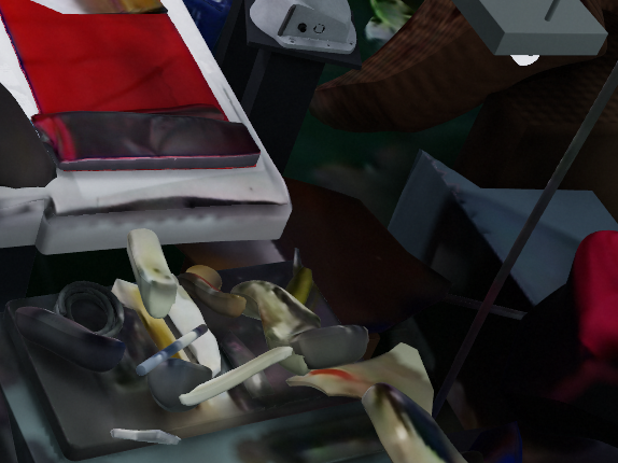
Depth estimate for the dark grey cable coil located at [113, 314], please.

Somewhere near 6.6 ft.

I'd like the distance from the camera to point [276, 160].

Its depth is about 9.7 ft.

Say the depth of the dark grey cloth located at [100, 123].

7.6 ft from the camera.

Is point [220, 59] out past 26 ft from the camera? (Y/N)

N

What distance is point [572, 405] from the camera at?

I'd say 8.3 ft.

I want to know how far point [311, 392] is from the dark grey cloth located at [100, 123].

It's about 2.0 ft.

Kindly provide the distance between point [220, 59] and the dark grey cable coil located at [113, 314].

Just about 4.7 ft.

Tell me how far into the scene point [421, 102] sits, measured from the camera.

Somewhere near 10.5 ft.

